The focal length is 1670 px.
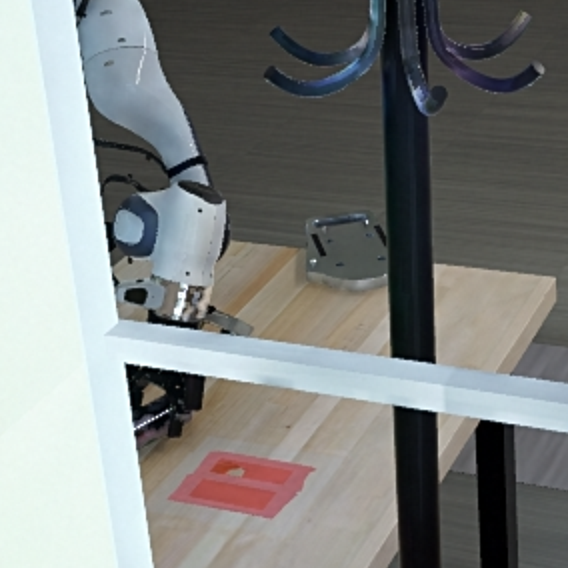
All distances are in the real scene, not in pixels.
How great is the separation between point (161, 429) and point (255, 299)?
0.464 m

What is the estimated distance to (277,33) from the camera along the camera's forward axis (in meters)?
1.268

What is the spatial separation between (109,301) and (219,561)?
1.096m

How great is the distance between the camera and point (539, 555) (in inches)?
128.63

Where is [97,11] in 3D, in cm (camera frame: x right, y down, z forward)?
(-27.1, -39.6, 241.5)

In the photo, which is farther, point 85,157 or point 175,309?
point 175,309

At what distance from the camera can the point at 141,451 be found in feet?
7.608

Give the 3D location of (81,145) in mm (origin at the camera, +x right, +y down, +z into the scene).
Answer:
(-118, -81, 970)

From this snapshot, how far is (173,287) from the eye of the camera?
2.268 m

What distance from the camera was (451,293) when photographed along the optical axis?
2.683m

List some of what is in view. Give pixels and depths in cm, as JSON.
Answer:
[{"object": "film sheet", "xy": [277, 477], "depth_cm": 222.7}]

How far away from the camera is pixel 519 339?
8.309 feet

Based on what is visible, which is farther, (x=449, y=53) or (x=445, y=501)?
(x=445, y=501)

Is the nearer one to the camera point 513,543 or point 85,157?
point 85,157

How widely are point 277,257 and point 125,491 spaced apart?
1.813 metres

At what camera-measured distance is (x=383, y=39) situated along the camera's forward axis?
3.949 feet

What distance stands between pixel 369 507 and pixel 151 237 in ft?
1.574

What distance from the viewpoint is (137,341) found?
100.9 cm
